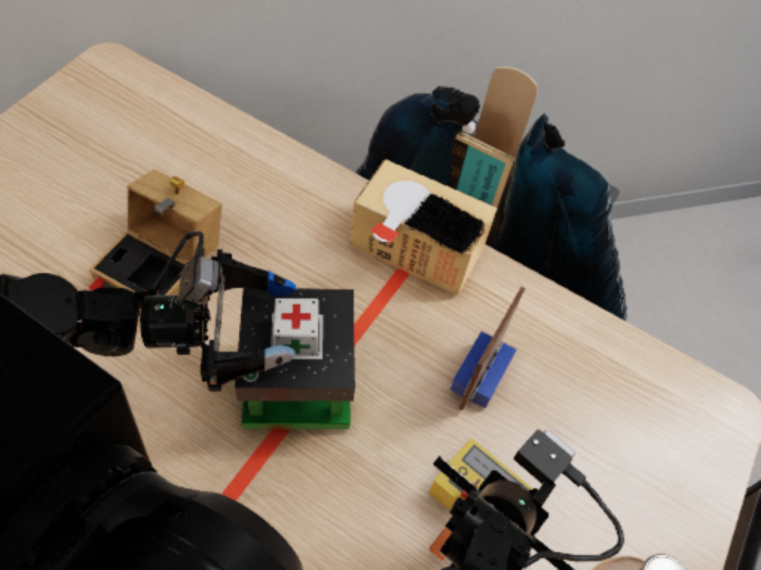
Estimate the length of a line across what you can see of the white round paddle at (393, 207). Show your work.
Real size: about 4.1 cm
Opposite edges: (383, 199), (407, 218)
Size in the image = sqrt((407 - 383)^2 + (218 - 199)^2) = 31 px
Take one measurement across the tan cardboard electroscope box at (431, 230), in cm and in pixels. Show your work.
Real size: about 18.6 cm
Opposite edges: (358, 197), (481, 253)
Size in the image = sqrt((481 - 358)^2 + (253 - 197)^2) = 135 px
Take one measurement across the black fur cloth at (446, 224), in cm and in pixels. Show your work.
Real size: about 8.8 cm
Opposite edges: (417, 207), (475, 240)
Size in the image = sqrt((475 - 417)^2 + (240 - 207)^2) = 67 px
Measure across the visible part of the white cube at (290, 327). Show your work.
Real size: about 4.7 cm
Opposite edges: (273, 327), (317, 327)
Size in the image = 317 - 273 = 44 px
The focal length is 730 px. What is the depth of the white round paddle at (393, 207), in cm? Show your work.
Depth = focal length * real size / size in the image = 730 * 4.1 / 31 = 96.5 cm
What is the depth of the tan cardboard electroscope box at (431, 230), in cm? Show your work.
Depth = focal length * real size / size in the image = 730 * 18.6 / 135 = 100.6 cm
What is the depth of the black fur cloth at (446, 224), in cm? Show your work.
Depth = focal length * real size / size in the image = 730 * 8.8 / 67 = 95.9 cm
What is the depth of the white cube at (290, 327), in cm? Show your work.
Depth = focal length * real size / size in the image = 730 * 4.7 / 44 = 78.0 cm
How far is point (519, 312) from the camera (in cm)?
101.1
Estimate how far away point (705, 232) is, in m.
2.148
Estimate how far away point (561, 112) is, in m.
1.698
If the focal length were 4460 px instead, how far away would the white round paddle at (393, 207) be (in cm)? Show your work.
Depth = focal length * real size / size in the image = 4460 * 4.1 / 31 = 589.9 cm
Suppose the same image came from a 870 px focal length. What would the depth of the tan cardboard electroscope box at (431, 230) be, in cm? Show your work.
Depth = focal length * real size / size in the image = 870 * 18.6 / 135 = 119.9 cm
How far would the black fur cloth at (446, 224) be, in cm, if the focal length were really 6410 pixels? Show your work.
Depth = focal length * real size / size in the image = 6410 * 8.8 / 67 = 841.9 cm
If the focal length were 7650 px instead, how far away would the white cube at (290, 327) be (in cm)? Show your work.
Depth = focal length * real size / size in the image = 7650 * 4.7 / 44 = 817.2 cm
